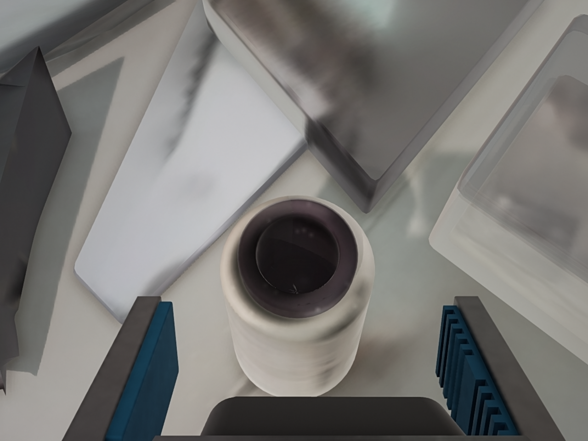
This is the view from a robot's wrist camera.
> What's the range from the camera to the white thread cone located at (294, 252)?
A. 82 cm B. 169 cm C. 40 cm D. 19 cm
D. 19 cm
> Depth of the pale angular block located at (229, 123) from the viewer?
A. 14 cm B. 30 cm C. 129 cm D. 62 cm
B. 30 cm
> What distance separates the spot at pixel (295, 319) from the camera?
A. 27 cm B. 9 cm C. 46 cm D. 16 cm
D. 16 cm
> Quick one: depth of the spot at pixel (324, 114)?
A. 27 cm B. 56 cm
A. 27 cm
